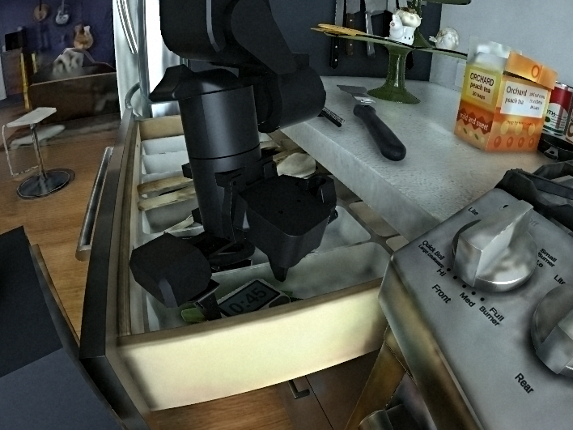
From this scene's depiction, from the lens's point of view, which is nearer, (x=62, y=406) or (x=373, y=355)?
(x=62, y=406)

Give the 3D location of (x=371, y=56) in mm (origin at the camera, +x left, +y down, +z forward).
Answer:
(-234, -428, 832)

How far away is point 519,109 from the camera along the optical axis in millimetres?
375

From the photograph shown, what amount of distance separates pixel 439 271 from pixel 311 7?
77.1cm

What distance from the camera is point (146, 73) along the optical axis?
0.700 meters

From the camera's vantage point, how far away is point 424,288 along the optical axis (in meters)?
0.181

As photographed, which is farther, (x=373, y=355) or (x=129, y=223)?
(x=373, y=355)

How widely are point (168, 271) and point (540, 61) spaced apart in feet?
2.957

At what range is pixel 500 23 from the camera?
679 mm

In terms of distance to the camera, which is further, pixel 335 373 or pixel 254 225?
pixel 335 373

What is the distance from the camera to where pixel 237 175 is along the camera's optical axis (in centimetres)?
23.6

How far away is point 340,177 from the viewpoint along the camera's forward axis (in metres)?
0.380

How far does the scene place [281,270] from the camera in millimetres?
345

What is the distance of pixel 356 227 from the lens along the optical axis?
0.449m

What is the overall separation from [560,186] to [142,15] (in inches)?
32.73

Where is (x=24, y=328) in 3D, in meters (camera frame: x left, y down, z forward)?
(0.137, 0.061, 0.134)

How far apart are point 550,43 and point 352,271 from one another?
74.1cm
